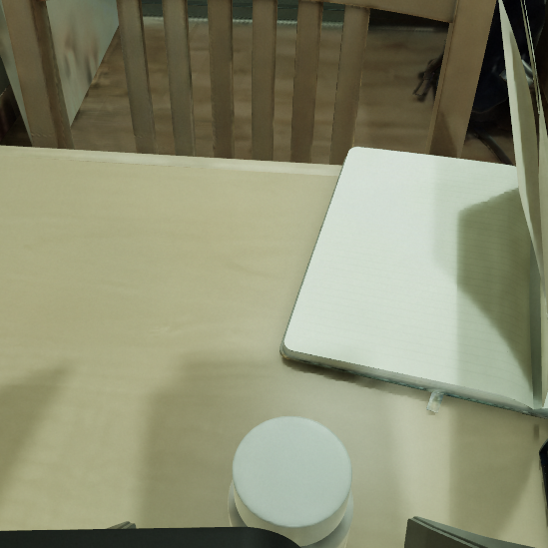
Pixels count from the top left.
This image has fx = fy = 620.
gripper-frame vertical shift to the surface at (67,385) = Down 4 in.
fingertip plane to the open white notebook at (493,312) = 8 in.
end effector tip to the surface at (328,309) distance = 9 in.
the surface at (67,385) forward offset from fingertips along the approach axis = 7 in.
